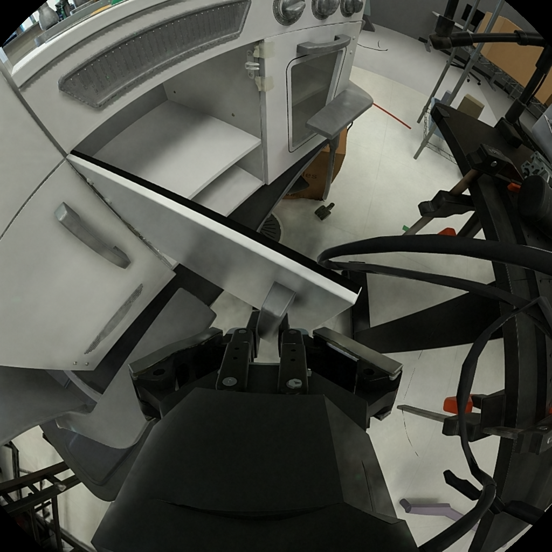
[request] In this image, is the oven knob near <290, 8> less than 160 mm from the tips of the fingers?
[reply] no
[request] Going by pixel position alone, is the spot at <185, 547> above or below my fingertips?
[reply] below
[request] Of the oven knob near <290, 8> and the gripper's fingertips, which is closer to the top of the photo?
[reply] the oven knob near <290, 8>
